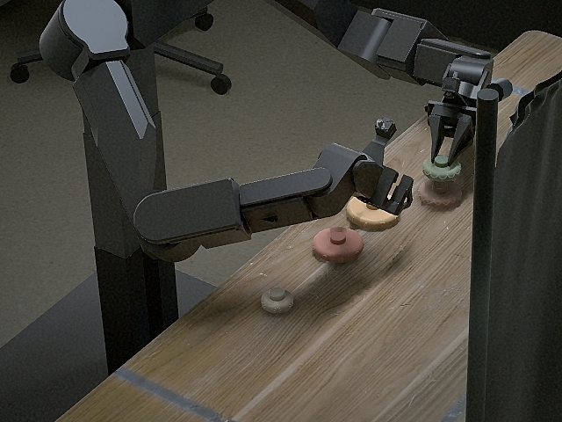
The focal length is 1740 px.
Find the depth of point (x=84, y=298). The camera is 384 cm from point (x=84, y=298).
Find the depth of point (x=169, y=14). The camera is 301 cm from point (x=169, y=14).
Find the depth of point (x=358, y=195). The camera is 282 cm from point (x=358, y=195).
